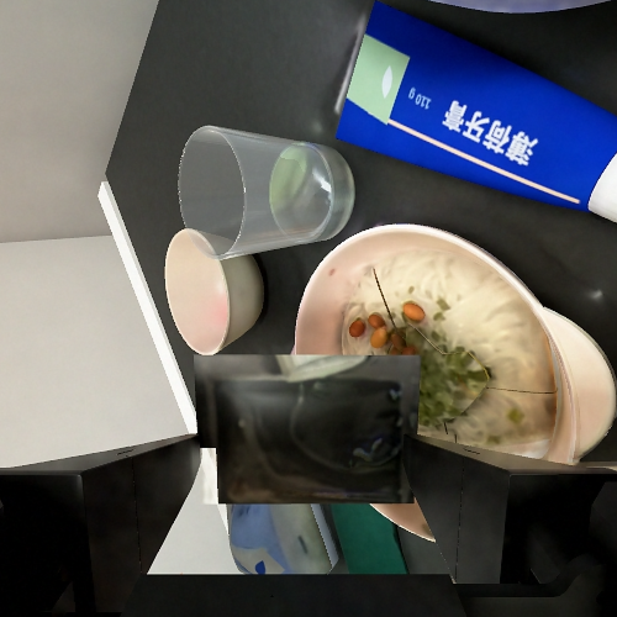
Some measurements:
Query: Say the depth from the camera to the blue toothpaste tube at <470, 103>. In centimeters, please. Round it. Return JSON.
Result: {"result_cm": 20}
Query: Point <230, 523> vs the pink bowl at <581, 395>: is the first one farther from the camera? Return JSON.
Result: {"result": true}
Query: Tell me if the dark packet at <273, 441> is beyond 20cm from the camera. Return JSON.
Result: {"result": false}
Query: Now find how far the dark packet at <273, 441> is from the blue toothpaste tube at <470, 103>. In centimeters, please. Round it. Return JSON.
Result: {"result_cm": 17}
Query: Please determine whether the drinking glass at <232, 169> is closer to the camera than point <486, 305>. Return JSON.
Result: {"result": false}
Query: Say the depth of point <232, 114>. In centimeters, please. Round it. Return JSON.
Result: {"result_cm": 37}
